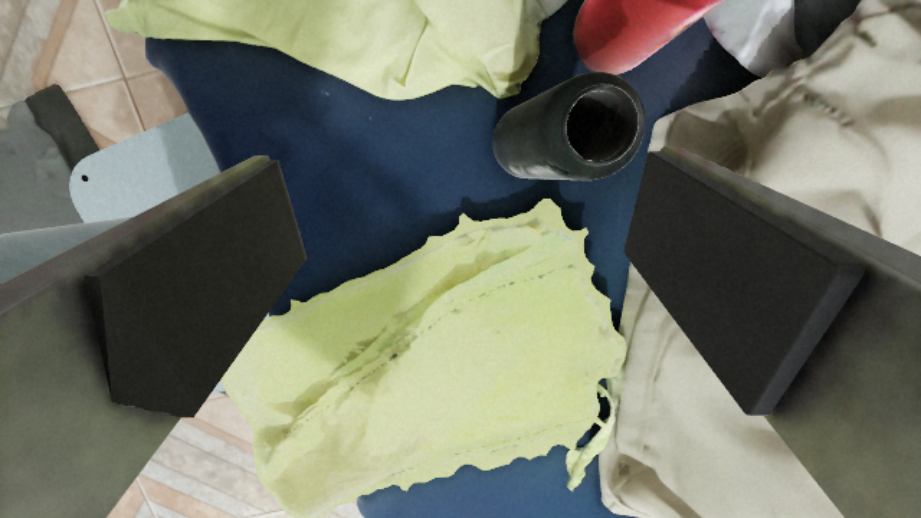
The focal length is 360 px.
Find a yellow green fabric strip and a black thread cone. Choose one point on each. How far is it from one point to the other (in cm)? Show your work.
Yellow green fabric strip: pixel (580, 459), depth ≈ 33.2 cm
Black thread cone: pixel (525, 146), depth ≈ 19.0 cm
Gap in the image plane ≈ 25.7 cm
Depth gap = 33.2 − 19.0 = 14.2 cm
Straight-line distance = √(gap in the image plane² + depth gap²) = √(25.7² + 14.2²) = 29.4 cm
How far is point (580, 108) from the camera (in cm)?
20.1
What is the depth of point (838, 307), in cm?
4.5
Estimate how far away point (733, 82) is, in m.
0.269
